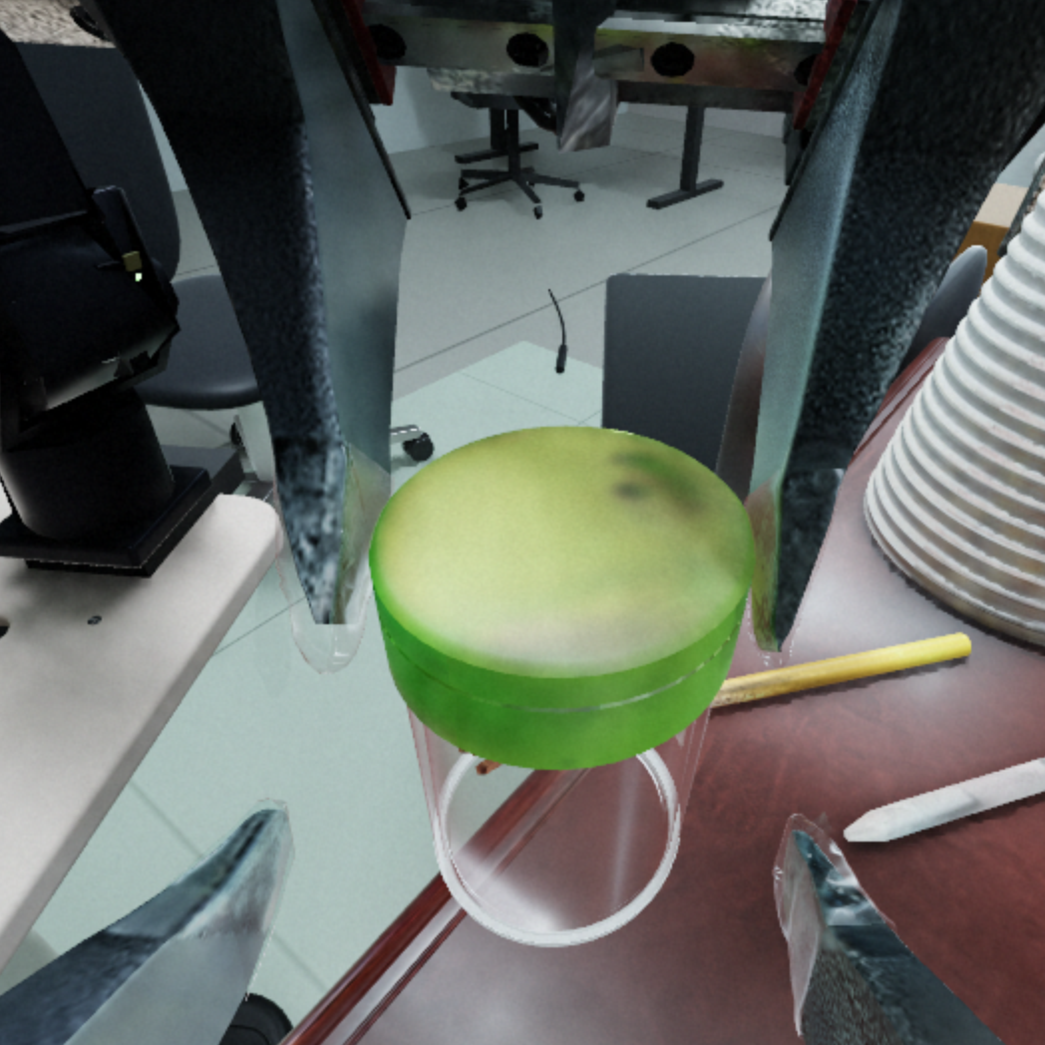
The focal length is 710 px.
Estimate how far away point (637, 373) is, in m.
1.013
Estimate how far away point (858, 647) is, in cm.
29.7
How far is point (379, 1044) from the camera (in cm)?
18.1
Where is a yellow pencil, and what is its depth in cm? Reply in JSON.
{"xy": [748, 691], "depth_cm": 26.7}
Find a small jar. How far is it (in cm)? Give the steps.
Pixel: (511, 571)
Opposite edges: (380, 633), (755, 558)
Apparent size = sqrt((755 - 380)^2 + (633 - 558)^2) = 382 px
Physical size ≈ 4.5 cm
Depth = focal length * physical size / apparent size = 710 * 4.5 / 382 = 8.4 cm
